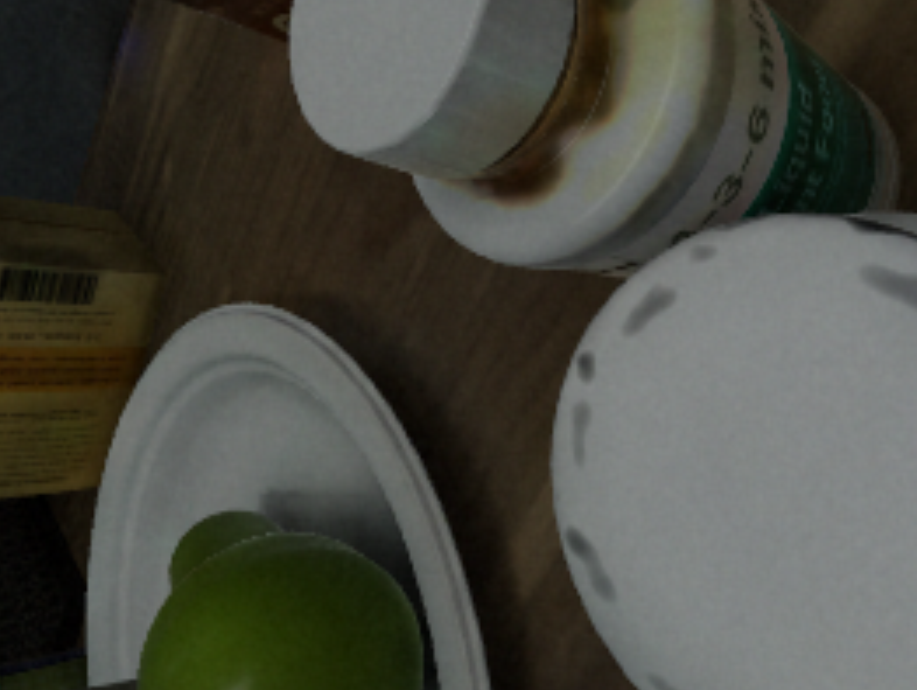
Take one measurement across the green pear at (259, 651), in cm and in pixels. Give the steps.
Actual size ~ 6.1 cm
Edges: (140, 651), (423, 651)
Apparent size = 423 - 140 = 283 px
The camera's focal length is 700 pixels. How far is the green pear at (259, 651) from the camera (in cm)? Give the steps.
Distance = focal length * actual size / apparent size = 700 * 6.1 / 283 = 15.1 cm
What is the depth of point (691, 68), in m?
0.063
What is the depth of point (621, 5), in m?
0.065
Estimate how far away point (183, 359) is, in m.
0.240
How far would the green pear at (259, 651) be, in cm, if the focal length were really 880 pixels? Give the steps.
Distance = focal length * actual size / apparent size = 880 * 6.1 / 283 = 19.0 cm
